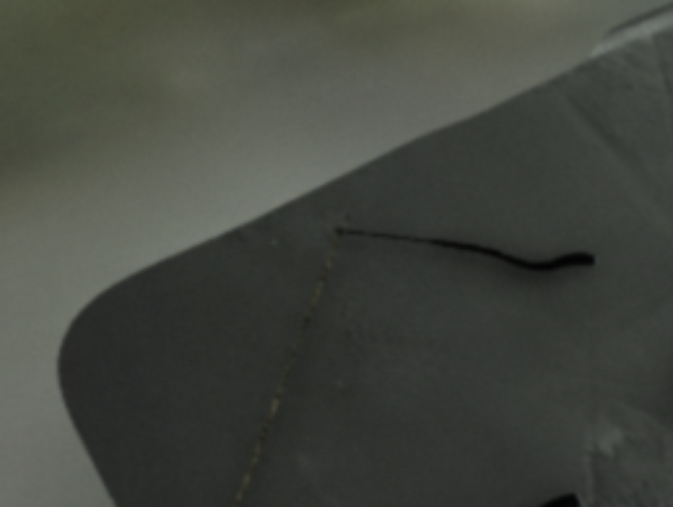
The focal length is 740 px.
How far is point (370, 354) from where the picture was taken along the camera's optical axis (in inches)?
12.48

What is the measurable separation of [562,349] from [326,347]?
99 mm

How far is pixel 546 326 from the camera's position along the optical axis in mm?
329

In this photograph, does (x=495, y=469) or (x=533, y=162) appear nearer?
(x=495, y=469)

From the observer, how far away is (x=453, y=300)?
1.105ft

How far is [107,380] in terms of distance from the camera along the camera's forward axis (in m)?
0.305

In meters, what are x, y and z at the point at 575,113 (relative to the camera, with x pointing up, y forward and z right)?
(0.081, 0.428, 0.137)

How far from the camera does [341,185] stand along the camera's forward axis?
0.384m

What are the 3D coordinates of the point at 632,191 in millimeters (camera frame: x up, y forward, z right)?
(33, 386, 151)

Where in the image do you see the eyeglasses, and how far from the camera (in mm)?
(570,503), 235 mm

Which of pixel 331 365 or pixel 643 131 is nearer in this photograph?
pixel 331 365

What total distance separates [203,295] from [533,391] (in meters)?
0.146

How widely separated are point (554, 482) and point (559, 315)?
7.7cm

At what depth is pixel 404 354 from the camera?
0.317m

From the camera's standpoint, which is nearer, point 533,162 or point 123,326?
point 123,326

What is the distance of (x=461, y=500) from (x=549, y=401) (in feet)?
0.186

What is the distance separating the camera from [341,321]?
328 millimetres

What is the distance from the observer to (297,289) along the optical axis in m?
0.339
